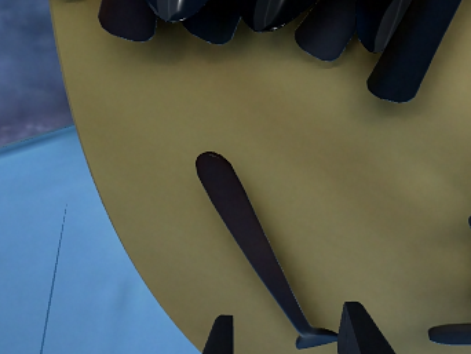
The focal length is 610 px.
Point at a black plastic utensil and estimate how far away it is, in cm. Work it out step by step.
Position in the image: (400, 73)
Edge pixels: (403, 13), (444, 34)
Apparent size = √((444 - 403)² + (34 - 13)²) = 46 px
Physical size ≈ 1.1 cm
Depth = focal length · physical size / apparent size = 610 · 1.1 / 46 = 14.6 cm
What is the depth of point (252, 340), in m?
0.26
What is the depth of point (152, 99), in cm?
17.1
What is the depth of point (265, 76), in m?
0.17
